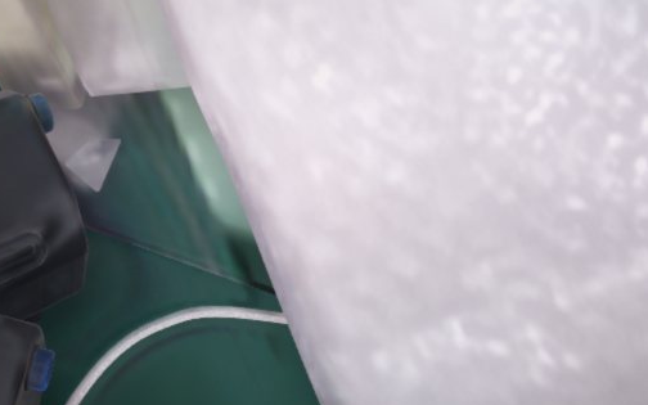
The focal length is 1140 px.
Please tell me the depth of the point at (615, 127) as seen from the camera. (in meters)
0.341 meters
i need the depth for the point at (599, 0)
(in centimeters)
34.2 centimeters
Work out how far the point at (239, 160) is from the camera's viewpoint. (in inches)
13.0 inches
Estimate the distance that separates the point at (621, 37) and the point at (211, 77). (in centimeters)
12.2 centimeters
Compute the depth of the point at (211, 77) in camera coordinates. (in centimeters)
33.4 centimeters
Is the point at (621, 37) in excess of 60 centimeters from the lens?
Nope
